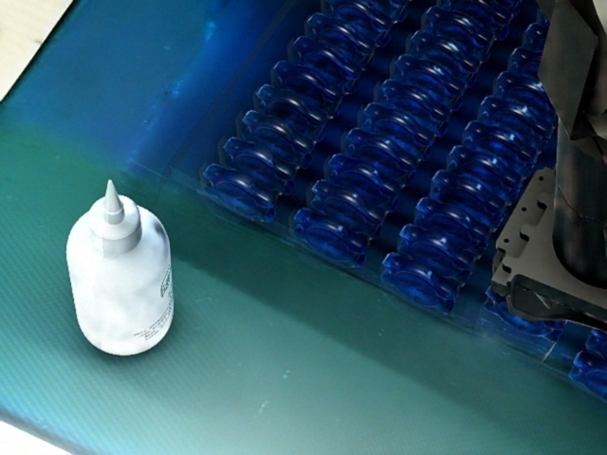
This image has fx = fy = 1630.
the white squeeze bottle at x=124, y=317 depth: 85.4 cm
the point at x=313, y=35 depth: 99.8 cm
the point at x=337, y=59 depth: 96.8 cm
the point at x=420, y=207 depth: 92.5 cm
the point at x=563, y=29 depth: 63.9 cm
the point at x=146, y=349 depth: 89.6 cm
camera depth of the point at x=110, y=248: 81.7 cm
